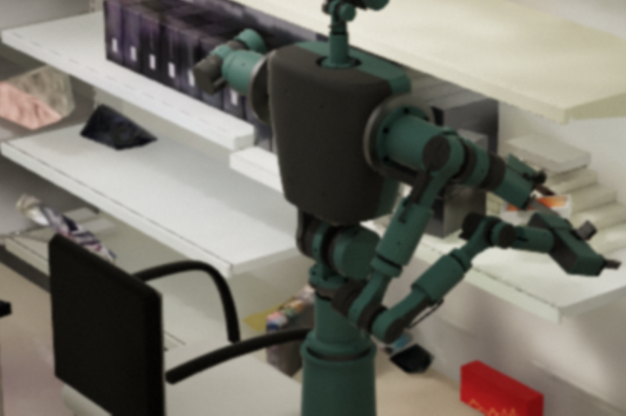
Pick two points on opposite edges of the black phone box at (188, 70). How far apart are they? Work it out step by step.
True size ≈ 18.4 cm
Edge pixels: (184, 94), (198, 27)
Apparent size = sqrt((198 - 184)^2 + (94 - 27)^2) = 68 px
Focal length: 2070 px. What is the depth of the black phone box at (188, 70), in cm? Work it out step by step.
Distance from the camera = focal length * true size / apparent size = 2070 * 18.4 / 68 = 560.1 cm
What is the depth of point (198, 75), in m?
4.375
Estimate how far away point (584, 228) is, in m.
4.012
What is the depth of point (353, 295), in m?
3.824
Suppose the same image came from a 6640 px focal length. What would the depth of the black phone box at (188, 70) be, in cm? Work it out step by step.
Distance from the camera = focal length * true size / apparent size = 6640 * 18.4 / 68 = 1796.7 cm
